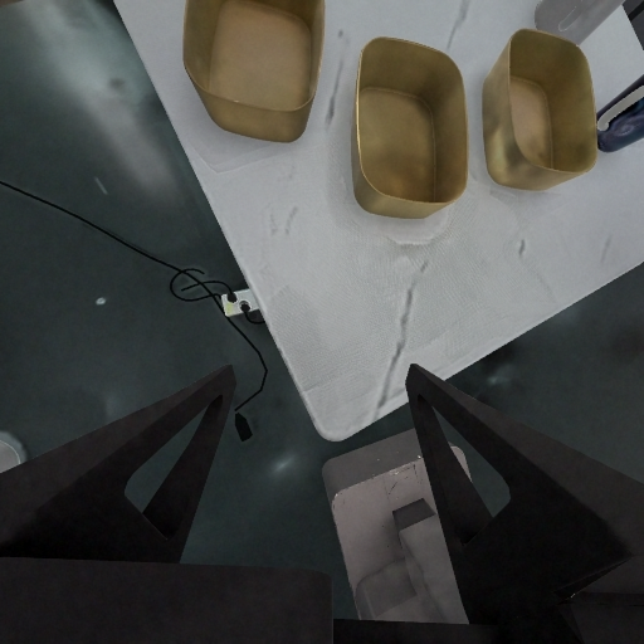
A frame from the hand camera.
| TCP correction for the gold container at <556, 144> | Right by 12 inches, up by 5 inches |
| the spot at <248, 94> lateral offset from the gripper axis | Left by 3 inches |
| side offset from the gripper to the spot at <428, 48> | Right by 4 inches |
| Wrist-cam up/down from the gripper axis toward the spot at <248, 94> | Up |
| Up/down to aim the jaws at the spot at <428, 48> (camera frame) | Up |
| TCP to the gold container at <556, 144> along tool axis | 12 inches |
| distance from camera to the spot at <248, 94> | 9 inches |
